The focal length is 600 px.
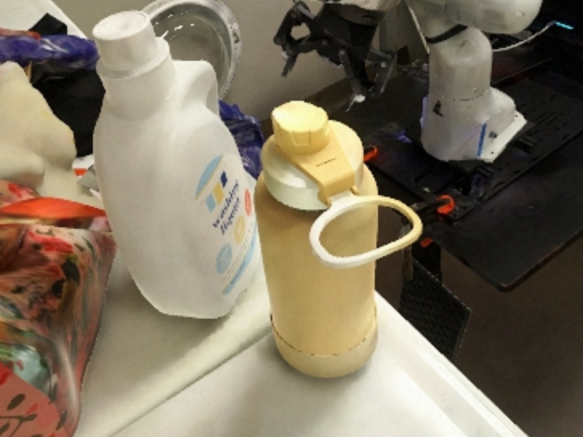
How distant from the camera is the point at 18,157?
2.043ft

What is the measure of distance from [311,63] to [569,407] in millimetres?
1541

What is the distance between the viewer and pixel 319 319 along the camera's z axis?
480 mm

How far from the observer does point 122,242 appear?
51.8 centimetres

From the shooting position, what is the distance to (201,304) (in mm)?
571

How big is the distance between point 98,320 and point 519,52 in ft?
4.043

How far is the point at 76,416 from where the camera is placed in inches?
21.23

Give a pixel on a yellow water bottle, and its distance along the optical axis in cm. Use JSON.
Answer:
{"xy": [332, 248], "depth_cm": 41.5}

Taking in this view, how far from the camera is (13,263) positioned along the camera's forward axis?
552mm

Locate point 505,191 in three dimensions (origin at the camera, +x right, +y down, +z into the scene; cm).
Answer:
(41.4, -5.7, 119.7)

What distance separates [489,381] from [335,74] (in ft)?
4.664

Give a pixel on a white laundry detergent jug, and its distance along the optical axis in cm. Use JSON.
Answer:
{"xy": [213, 239], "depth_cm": 54.1}

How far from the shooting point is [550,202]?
3.816ft

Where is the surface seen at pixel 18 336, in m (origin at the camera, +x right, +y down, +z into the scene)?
(-0.205, 0.088, 0.452)

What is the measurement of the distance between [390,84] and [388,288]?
764 mm

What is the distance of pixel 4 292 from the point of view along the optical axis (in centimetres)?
49.4
